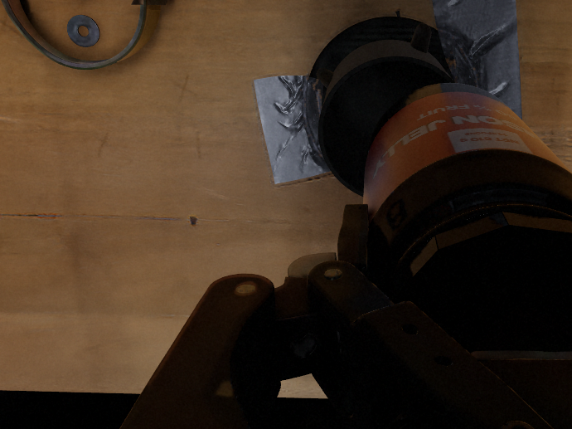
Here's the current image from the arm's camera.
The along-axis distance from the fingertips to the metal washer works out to 18 cm.
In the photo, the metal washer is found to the left of the gripper.
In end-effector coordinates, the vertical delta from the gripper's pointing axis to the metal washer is 5 cm up.
